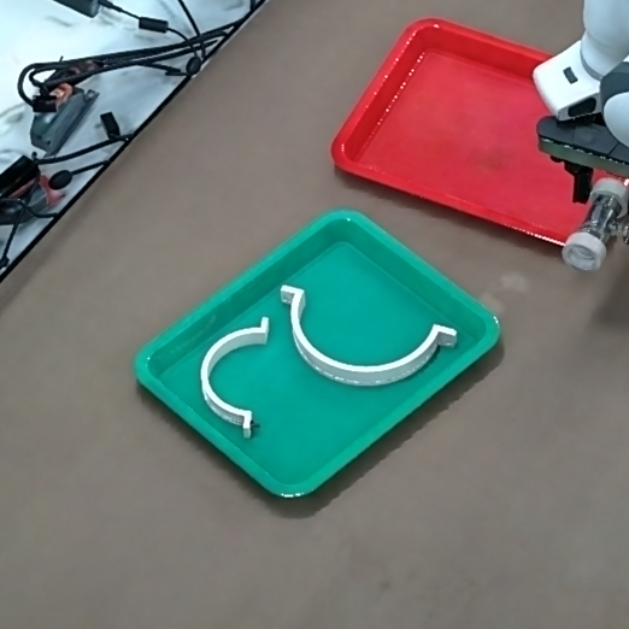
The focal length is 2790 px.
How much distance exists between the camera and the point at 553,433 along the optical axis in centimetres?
297.0

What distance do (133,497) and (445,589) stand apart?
0.346 metres

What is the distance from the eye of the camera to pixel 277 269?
10.138 ft

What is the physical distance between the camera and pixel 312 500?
2921mm

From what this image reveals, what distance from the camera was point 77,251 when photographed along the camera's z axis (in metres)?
3.143

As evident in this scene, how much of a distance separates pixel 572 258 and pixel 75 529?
60.2 cm

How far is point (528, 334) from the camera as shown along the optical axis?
3055 millimetres

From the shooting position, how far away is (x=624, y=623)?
2818 mm

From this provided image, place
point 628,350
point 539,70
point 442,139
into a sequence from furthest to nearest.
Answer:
point 442,139
point 628,350
point 539,70

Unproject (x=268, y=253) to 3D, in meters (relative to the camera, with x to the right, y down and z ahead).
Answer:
(-0.052, -0.068, 3.135)

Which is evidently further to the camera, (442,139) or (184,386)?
(442,139)

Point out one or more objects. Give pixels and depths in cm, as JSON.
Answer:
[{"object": "silver valve", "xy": [609, 190], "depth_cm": 299.5}, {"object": "large white pipe clamp", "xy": [350, 378], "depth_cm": 300.6}]

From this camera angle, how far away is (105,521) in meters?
2.910

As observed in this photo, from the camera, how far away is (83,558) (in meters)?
2.882

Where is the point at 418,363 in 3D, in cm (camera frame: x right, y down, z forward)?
(11.3, 5.3, 301.7)

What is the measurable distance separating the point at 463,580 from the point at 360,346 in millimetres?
320

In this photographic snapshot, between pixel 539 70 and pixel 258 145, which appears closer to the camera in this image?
pixel 539 70

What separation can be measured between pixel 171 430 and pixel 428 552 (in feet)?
1.031
